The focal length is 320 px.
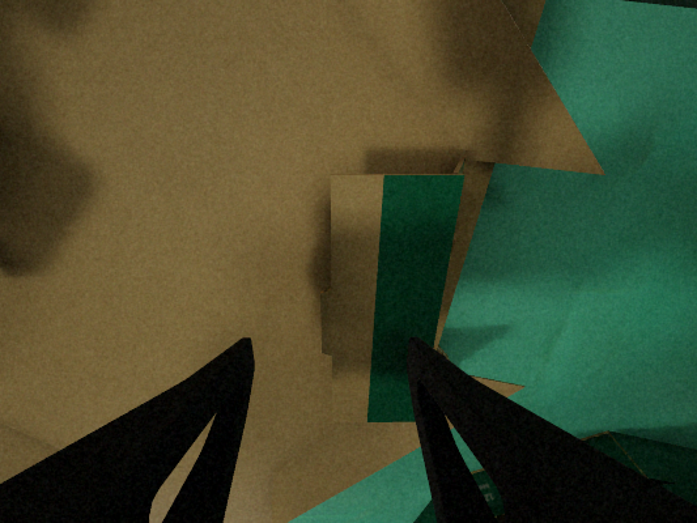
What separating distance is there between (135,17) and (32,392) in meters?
0.22

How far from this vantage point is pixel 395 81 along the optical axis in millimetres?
123

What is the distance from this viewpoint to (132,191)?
137 millimetres

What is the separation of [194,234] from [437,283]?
0.365 feet

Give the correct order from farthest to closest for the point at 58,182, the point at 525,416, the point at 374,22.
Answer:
the point at 58,182 > the point at 374,22 > the point at 525,416

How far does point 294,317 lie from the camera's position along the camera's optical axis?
0.561 ft

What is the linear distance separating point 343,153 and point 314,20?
0.05 metres

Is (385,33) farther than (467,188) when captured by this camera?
No

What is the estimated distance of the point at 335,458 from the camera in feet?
0.71

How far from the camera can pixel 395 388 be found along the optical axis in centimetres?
14.8

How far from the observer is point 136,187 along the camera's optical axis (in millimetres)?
136

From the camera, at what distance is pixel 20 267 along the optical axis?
0.493 ft

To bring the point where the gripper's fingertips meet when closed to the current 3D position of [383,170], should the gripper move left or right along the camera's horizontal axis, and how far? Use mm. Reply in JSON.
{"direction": "right", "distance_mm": 22}

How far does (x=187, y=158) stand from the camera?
13.2 cm

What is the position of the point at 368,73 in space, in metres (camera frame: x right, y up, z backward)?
(0.007, 0.071, -0.121)

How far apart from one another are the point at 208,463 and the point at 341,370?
0.07 m

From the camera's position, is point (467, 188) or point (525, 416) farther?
point (467, 188)

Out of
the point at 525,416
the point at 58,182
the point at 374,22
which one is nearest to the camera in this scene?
the point at 525,416

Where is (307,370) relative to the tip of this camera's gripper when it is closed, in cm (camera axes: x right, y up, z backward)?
(-1.8, -3.3, -7.4)

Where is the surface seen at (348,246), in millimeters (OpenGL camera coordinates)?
(0, 5, -114)

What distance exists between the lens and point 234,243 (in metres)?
0.15

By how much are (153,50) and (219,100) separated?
2.7cm

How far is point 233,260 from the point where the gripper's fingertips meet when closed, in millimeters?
71

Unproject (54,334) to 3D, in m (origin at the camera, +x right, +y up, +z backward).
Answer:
(-0.162, -0.040, -0.169)

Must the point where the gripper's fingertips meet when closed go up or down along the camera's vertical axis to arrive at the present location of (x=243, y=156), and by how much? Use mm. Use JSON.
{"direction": "up", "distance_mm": 77}

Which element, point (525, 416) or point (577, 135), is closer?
point (525, 416)

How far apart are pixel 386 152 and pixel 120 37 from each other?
107mm
